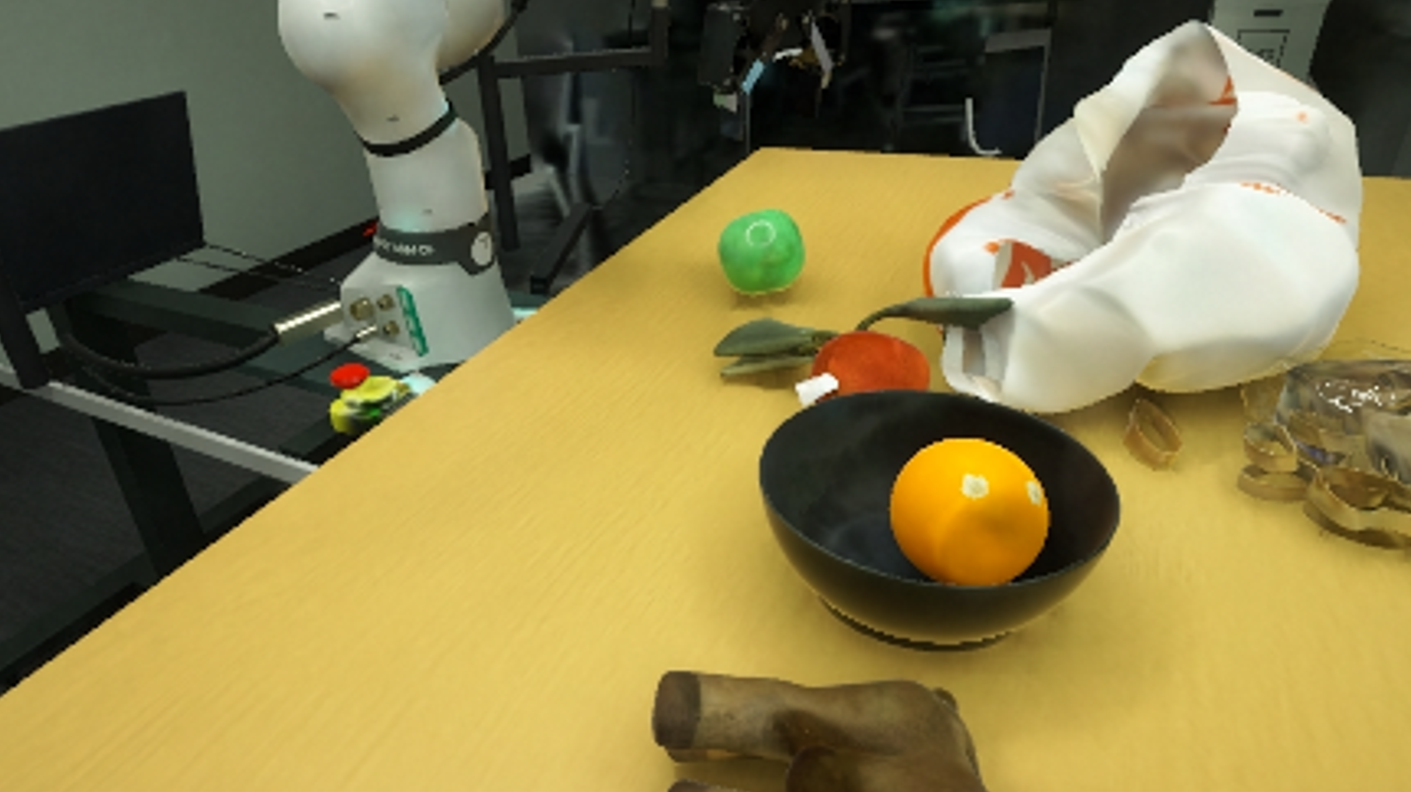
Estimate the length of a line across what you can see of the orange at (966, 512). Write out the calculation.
Real size ≈ 7.3 cm
Edge pixels: (891, 512), (1047, 512)
Apparent size = 1047 − 891 = 156 px
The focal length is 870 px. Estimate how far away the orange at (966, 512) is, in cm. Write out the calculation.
Distance from the camera = focal length × real size ÷ apparent size = 870 × 7.3 ÷ 156 = 40.7 cm
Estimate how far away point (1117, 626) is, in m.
0.42
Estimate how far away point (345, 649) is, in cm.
44.4
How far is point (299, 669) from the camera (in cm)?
43.4
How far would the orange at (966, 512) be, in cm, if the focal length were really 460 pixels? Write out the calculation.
Distance from the camera = focal length × real size ÷ apparent size = 460 × 7.3 ÷ 156 = 21.5 cm
